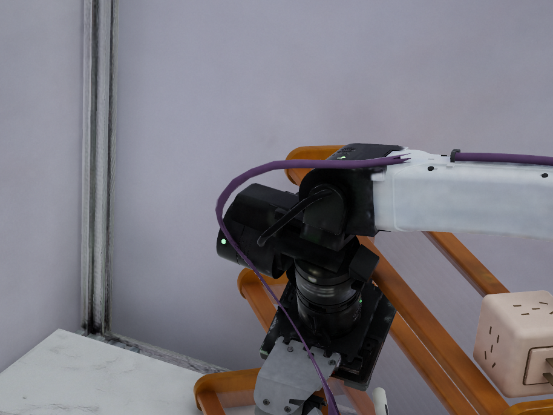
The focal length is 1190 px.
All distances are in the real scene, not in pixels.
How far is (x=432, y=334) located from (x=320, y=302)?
0.380ft

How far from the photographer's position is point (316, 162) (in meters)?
0.932

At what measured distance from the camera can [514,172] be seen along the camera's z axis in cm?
89.9

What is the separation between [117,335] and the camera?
4.970 ft

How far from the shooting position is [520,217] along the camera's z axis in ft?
2.953

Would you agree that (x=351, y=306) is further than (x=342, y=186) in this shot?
Yes

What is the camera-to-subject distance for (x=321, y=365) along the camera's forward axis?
104.7 centimetres

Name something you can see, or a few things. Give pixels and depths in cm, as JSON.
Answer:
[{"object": "beige socket cube", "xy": [509, 329], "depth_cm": 85.2}]

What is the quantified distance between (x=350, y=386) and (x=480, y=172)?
0.264 metres

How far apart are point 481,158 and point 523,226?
62 millimetres

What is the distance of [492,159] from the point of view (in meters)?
0.915

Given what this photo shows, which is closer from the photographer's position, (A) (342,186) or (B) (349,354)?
(A) (342,186)

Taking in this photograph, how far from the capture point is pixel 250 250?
1.008 m

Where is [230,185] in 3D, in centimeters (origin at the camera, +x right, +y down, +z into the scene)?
(-3.7, -1.8, 95.5)

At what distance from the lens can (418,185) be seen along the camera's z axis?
36.44 inches

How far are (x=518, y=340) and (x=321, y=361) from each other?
0.250 meters

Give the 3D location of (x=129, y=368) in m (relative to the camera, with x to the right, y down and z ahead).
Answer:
(-0.173, 0.189, 1.399)

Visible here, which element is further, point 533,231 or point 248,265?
point 248,265
